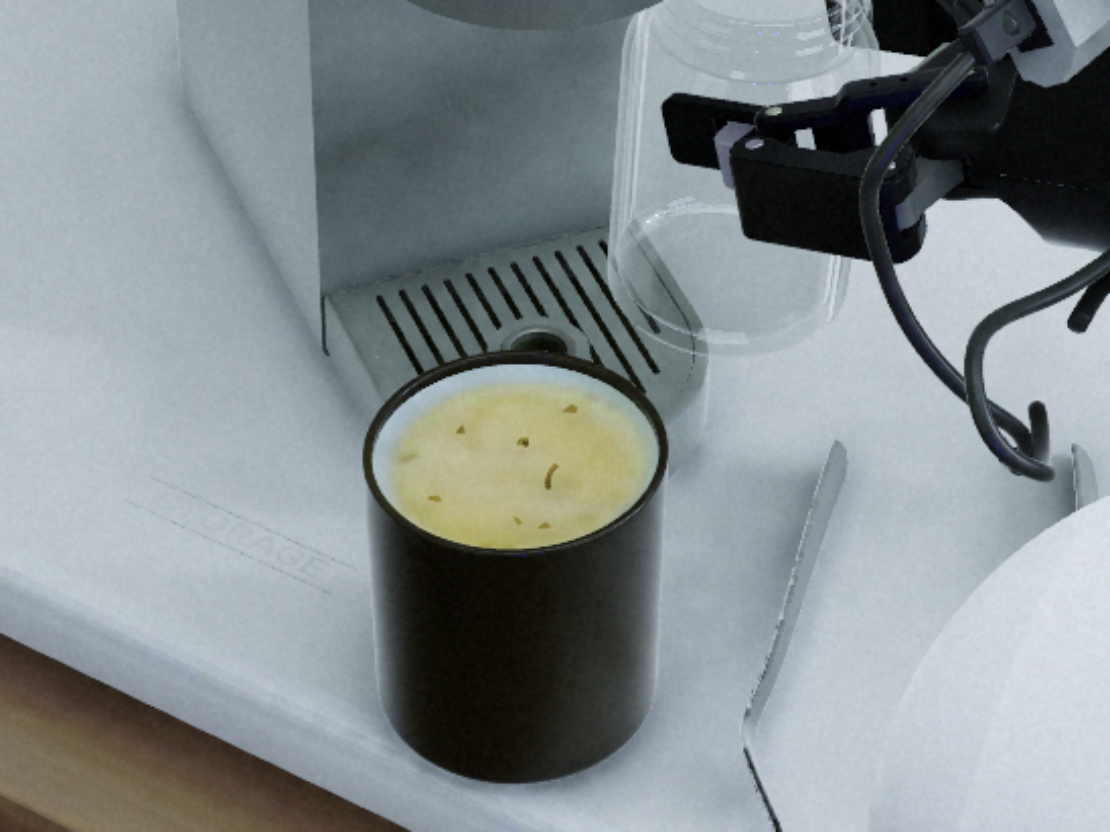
Query: What's the distance to the coffee maker drip tray located at (373, 391) from the camera position?
A) 2.8 m
B) 1.9 m
C) 0.9 m
D) 1.3 m
Result: D
Query: Quick one: is the dark brown tapered cup located at (545, 480) under 0.1 m wide?
A) Yes
B) No
Result: A
